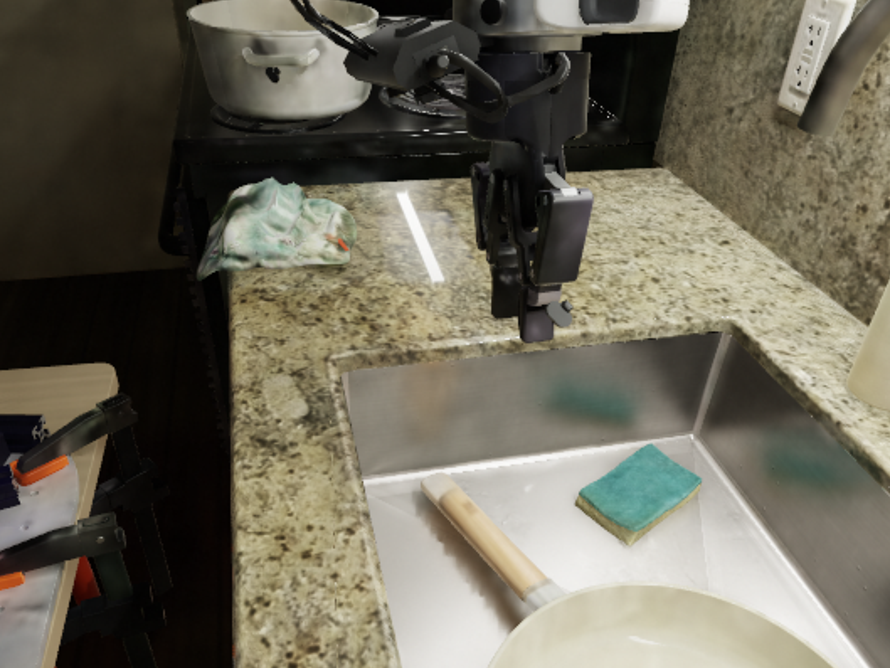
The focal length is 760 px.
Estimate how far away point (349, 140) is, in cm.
97.3
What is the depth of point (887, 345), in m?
0.604
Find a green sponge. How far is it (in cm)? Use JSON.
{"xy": [651, 480], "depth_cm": 75.7}
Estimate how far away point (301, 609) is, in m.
0.450
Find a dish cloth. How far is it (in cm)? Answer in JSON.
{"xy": [256, 233], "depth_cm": 80.1}
